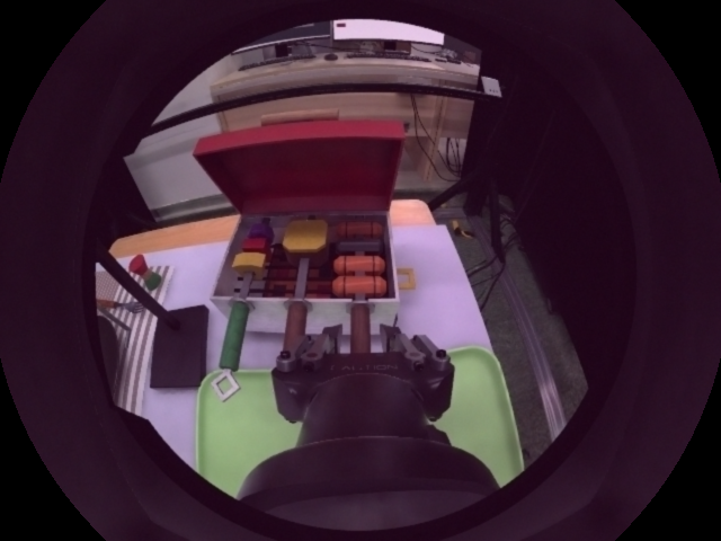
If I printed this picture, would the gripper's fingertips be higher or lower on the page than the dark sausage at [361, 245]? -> lower
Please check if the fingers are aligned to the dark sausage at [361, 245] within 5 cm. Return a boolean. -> false
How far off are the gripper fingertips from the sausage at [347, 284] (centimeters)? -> 4.4 cm
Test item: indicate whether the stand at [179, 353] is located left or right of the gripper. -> left
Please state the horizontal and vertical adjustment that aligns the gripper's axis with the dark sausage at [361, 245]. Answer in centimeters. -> right by 0.1 cm, up by 7.7 cm
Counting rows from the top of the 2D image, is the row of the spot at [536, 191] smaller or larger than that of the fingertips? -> smaller
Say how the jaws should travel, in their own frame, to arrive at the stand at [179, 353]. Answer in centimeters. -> left by 24.2 cm, down by 6.0 cm, forward by 3.3 cm
